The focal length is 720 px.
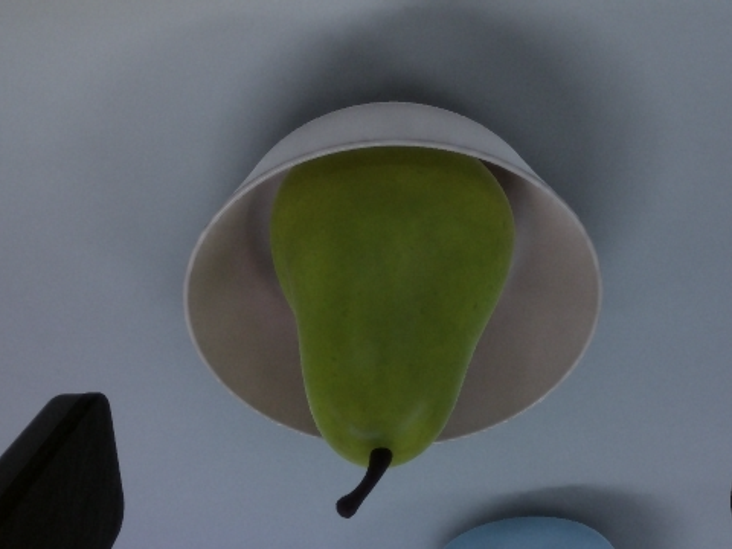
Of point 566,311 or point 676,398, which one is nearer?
point 566,311

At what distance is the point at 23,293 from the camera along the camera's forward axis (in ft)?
0.864

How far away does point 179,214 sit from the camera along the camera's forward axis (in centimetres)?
24.0

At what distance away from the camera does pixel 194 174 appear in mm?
230

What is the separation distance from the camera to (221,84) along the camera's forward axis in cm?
21.1

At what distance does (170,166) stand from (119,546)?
237mm

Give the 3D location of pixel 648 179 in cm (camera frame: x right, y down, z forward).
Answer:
(9.1, -3.1, 23.0)

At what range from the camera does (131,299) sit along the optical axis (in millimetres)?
265

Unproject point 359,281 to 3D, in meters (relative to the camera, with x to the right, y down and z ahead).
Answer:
(-0.002, 0.002, 0.172)

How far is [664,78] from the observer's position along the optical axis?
0.208 metres

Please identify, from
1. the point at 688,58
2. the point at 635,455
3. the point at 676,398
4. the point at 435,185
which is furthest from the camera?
the point at 635,455

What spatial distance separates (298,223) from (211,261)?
3.7cm

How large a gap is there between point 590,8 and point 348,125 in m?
0.075

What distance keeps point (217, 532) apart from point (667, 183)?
10.72 inches

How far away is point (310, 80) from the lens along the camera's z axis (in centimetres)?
20.9

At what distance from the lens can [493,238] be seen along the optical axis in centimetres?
18.3

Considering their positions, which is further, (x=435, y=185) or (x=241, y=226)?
(x=241, y=226)

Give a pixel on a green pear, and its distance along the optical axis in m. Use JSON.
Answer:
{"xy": [346, 244], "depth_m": 0.174}
